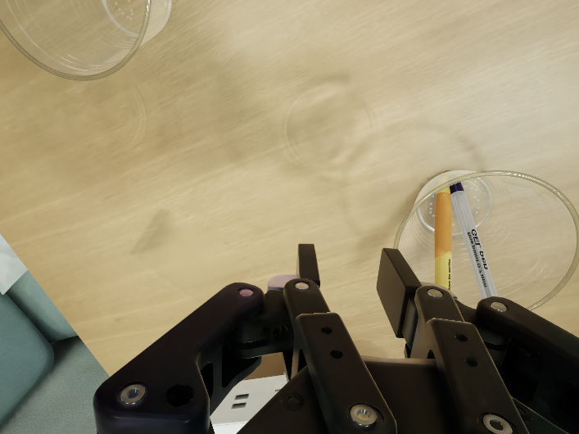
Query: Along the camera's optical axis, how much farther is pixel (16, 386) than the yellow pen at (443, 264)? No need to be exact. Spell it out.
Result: twenty-one inches
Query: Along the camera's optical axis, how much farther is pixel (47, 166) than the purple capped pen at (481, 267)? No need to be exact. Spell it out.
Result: four inches
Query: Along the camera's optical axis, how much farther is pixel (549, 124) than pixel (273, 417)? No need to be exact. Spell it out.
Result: seven inches
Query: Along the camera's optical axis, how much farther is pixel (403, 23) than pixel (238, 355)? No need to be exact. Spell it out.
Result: five inches
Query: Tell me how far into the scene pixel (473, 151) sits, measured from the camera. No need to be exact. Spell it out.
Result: ten inches
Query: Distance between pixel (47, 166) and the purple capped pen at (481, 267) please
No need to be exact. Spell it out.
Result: fourteen inches
